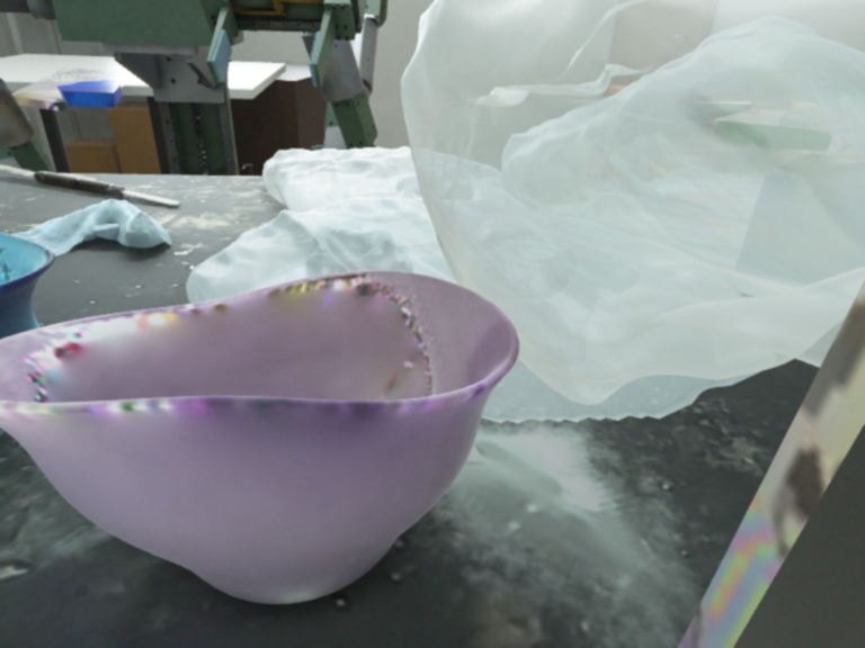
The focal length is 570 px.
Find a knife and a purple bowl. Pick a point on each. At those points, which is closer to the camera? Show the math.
Knife: pixel (60, 178), depth ≈ 46.4 cm
Purple bowl: pixel (238, 408), depth ≈ 10.2 cm
Compare the depths: 10.2 < 46.4
Closer to the camera: purple bowl
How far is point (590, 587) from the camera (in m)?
0.165
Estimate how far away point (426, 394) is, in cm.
19.1
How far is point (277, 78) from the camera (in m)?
2.219
